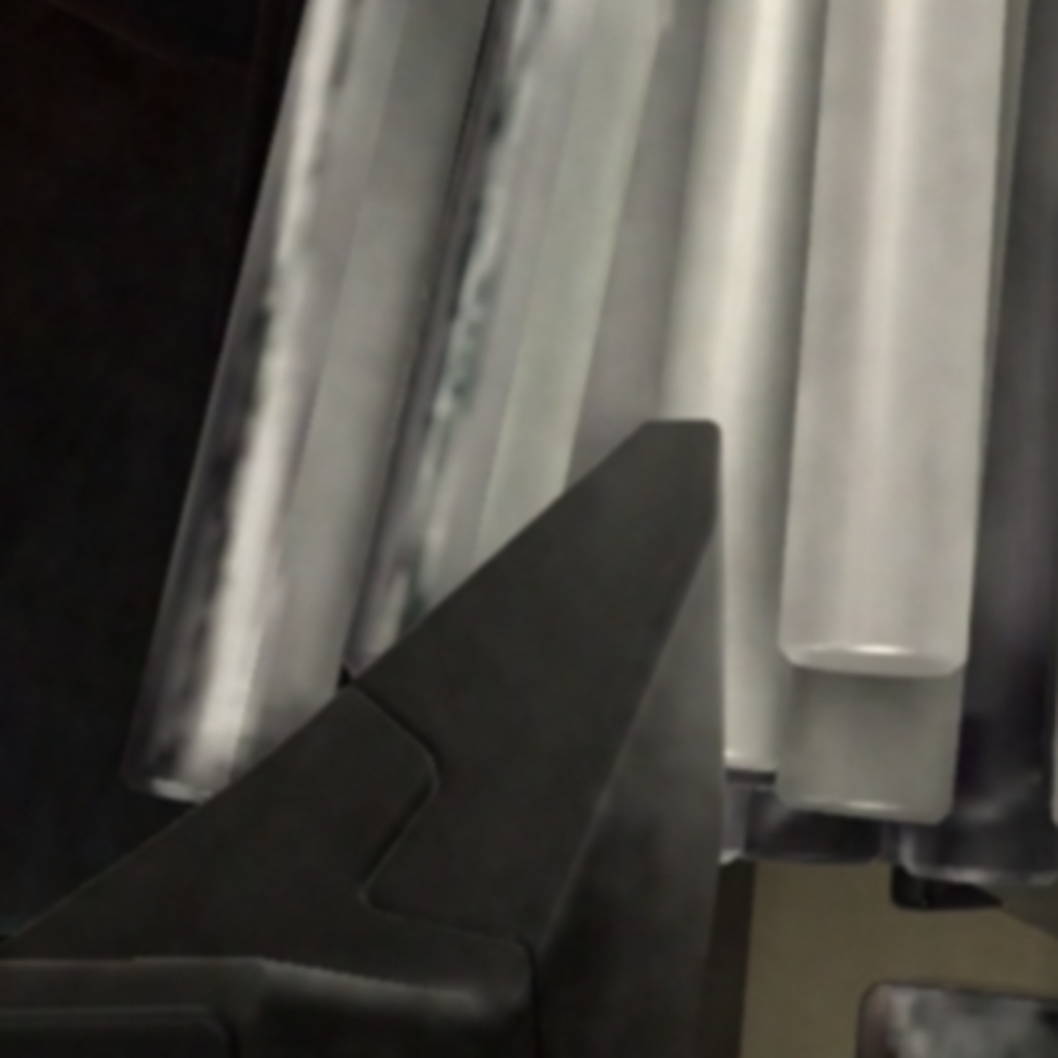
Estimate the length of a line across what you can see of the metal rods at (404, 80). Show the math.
Real size: about 1.3 cm
Edge pixels: (295, 54), (468, 96)
Size in pixels = sqrt((468 - 295)^2 + (96 - 54)^2) = 178 px
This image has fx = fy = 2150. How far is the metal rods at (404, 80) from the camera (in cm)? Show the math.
Distance from the camera = focal length * real size / size in pixels = 2150 * 1.3 / 178 = 15.7 cm
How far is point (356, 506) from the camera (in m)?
0.15
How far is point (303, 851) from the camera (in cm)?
6.5
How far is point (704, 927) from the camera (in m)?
0.10
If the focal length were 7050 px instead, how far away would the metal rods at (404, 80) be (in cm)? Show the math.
Distance from the camera = focal length * real size / size in pixels = 7050 * 1.3 / 178 = 51.5 cm
